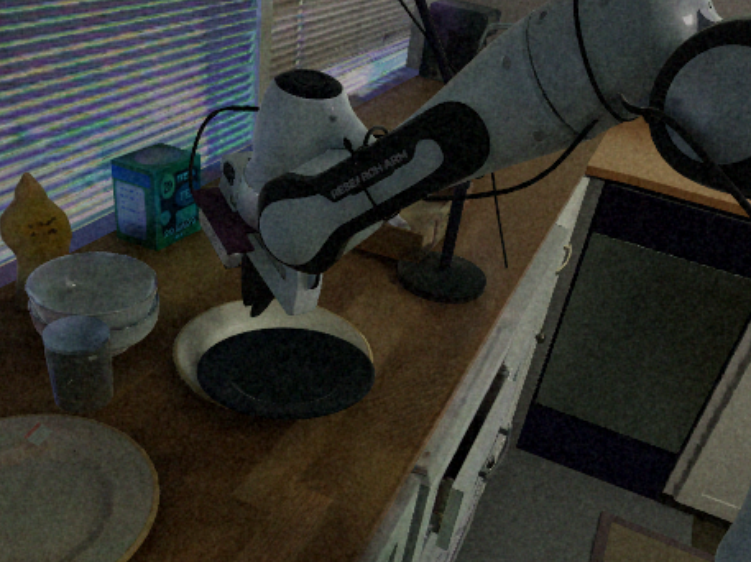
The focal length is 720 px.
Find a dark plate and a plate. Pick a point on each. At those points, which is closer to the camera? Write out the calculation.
Dark plate: at (344, 372), depth ≈ 91.8 cm
Plate: at (28, 502), depth ≈ 71.1 cm
Comparison: 71.1 < 91.8
Closer to the camera: plate
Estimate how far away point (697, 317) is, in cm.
192.1
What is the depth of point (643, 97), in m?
0.53
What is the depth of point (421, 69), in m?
2.28
